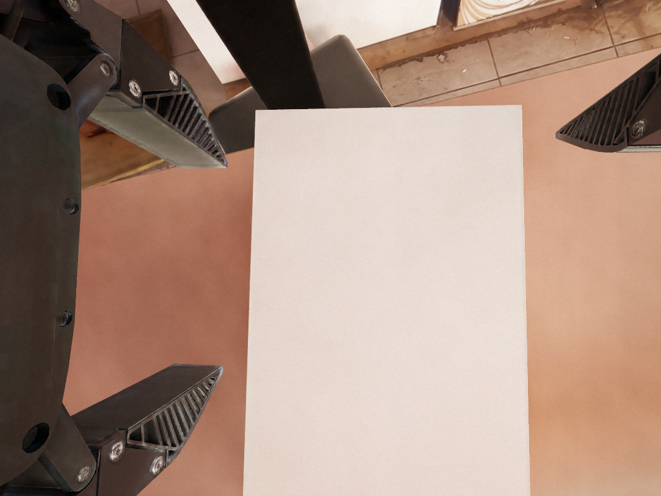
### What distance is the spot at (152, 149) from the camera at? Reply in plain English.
The camera is separated from the spot at (152, 149) by 150mm.

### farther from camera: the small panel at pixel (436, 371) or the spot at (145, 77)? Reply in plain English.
Out of the small panel at pixel (436, 371) and the spot at (145, 77), the one further from the camera is the small panel at pixel (436, 371).

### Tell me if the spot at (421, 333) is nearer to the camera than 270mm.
Yes.

